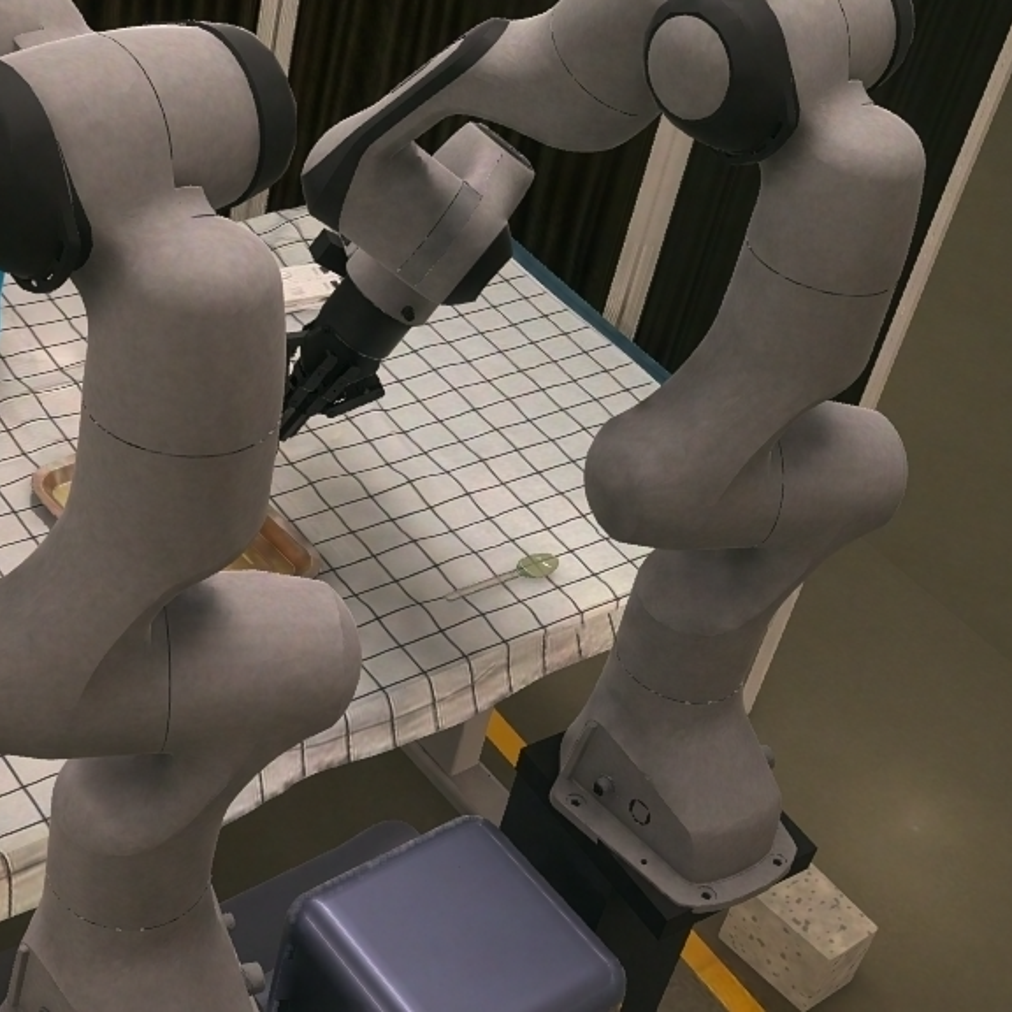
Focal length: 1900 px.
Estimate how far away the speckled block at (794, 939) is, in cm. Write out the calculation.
Real size ≈ 15.0 cm
Edges: (760, 974), (842, 892)
Apparent size = sqrt((842 - 760)^2 + (974 - 892)^2) = 116 px
Depth = focal length * real size / apparent size = 1900 * 15.0 / 116 = 245.7 cm
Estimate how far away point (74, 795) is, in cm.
121.1
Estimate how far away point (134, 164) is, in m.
0.976
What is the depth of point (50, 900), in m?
1.268
